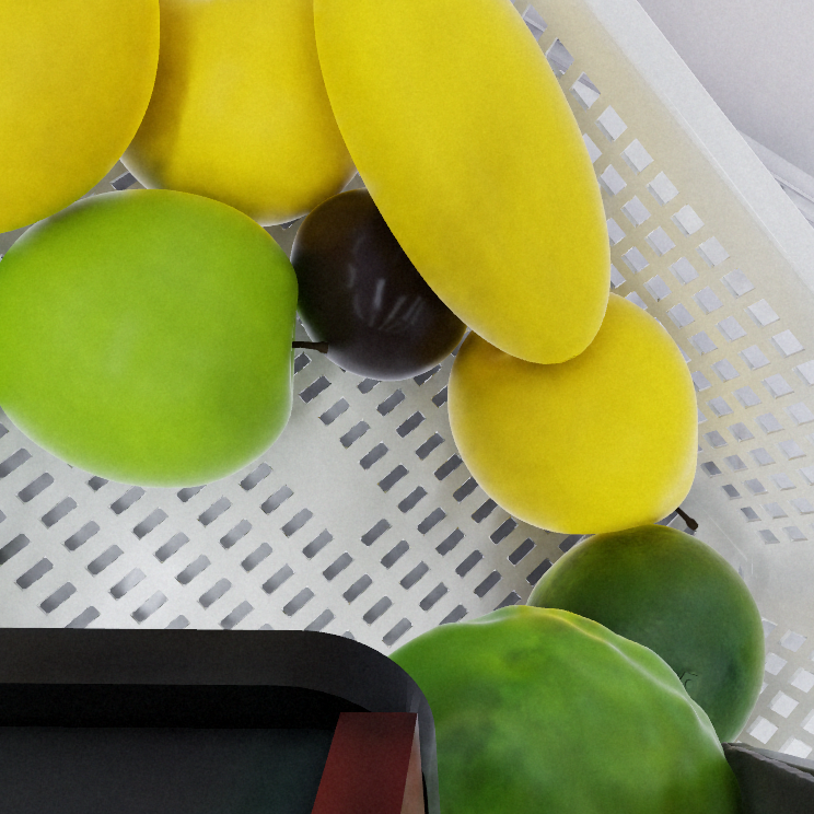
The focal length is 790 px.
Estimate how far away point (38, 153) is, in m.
0.154
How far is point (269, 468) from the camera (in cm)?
25.5
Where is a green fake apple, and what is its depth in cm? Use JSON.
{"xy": [92, 349], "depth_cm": 16.8}
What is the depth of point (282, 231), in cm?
25.6
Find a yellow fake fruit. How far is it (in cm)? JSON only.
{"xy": [607, 425], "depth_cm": 20.1}
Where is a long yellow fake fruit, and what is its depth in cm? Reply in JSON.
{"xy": [534, 214], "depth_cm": 16.9}
